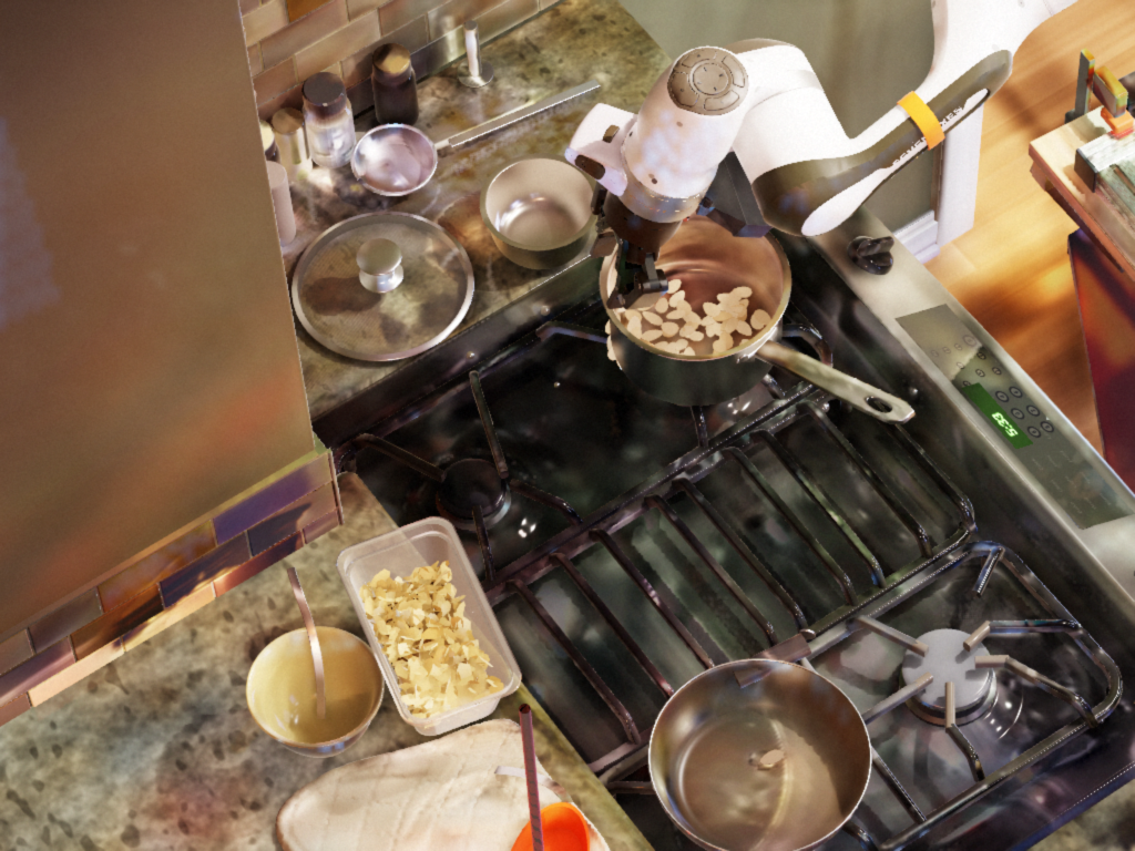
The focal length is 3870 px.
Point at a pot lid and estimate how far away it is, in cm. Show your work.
Position in the image: (422, 286)
Edges: (291, 286), (474, 286)
Size in pixels = 474 - 291 = 183 px
Physical size ≈ 18.6 cm
Distance from the camera = focal length * physical size / size in pixels = 3870 * 18.6 / 183 = 393.3 cm
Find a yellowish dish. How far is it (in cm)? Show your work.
Position in the image: (319, 689)
Edges: (253, 718), (347, 631)
Size in pixels = sqrt((347 - 253)^2 + (718 - 631)^2) = 128 px
Physical size ≈ 11.7 cm
Distance from the camera = focal length * physical size / size in pixels = 3870 * 11.7 / 128 = 353.7 cm
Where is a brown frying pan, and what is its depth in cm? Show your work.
Position in the image: (714, 747)
Edges: (663, 808), (857, 711)
Size in pixels = sqrt((857 - 663)^2 + (808 - 711)^2) = 217 px
Physical size ≈ 20.1 cm
Distance from the camera = focal length * physical size / size in pixels = 3870 * 20.1 / 217 = 358.5 cm
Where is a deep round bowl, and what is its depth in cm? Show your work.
Position in the image: (524, 224)
Edges: (538, 152), (538, 269)
Size in pixels = 269 - 152 = 117 px
Physical size ≈ 12.3 cm
Distance from the camera = focal length * physical size / size in pixels = 3870 * 12.3 / 117 = 406.8 cm
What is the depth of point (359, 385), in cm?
389.4
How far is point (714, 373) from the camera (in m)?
3.746
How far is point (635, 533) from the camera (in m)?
3.794
